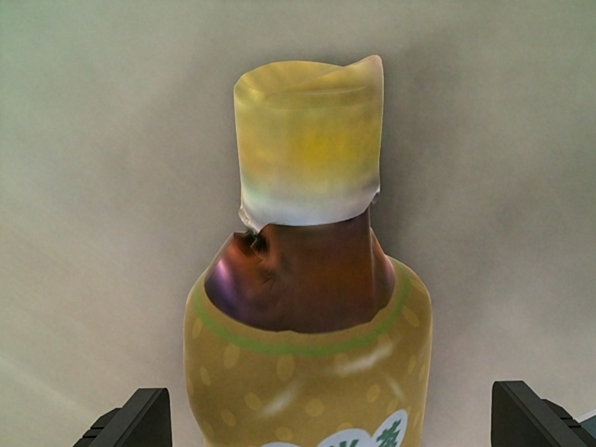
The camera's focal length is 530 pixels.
* **point (533, 123) target offset from the gripper tips:** Right by 57 mm, then up by 78 mm, then forward by 12 mm
* **jaw tip to point (156, 377) distance:** 84 mm
